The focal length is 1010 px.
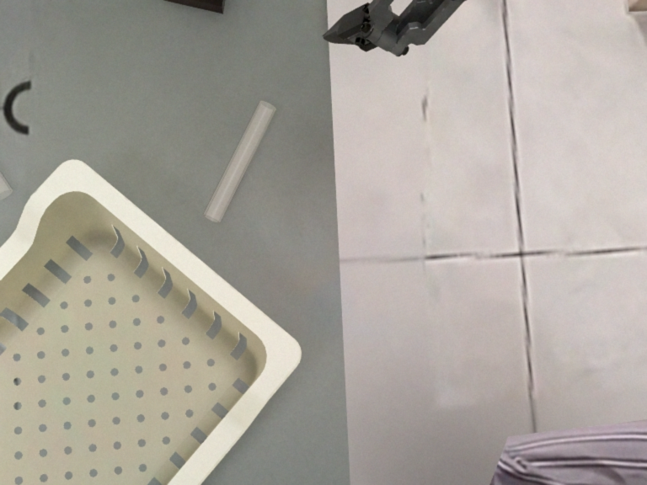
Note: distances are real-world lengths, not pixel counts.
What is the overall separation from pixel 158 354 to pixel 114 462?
0.07m

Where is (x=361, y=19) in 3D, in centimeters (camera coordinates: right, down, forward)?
(2.0, -11.6, 52.6)

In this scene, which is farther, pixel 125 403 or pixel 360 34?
pixel 125 403

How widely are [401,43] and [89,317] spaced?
0.28 m

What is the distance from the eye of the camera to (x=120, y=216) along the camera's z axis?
596 mm

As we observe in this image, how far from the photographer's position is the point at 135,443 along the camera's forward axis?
0.65 meters

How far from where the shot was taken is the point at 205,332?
66.3 cm

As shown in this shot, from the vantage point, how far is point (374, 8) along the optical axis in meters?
0.50

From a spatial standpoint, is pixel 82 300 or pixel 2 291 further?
pixel 82 300

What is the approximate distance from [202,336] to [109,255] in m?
0.08

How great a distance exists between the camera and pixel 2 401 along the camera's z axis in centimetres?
65.0

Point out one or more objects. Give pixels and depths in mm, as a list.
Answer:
- white plastic slotted basket (28, 253): 616 mm
- clear tube (263, 118): 682 mm

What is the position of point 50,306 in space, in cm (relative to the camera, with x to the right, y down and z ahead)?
(-17.9, 4.2, 66.4)

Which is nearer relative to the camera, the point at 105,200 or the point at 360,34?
the point at 360,34

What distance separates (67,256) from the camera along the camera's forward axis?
664 millimetres

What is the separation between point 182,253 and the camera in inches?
23.33

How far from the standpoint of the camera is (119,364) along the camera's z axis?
657mm

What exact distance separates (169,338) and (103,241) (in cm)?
8.0
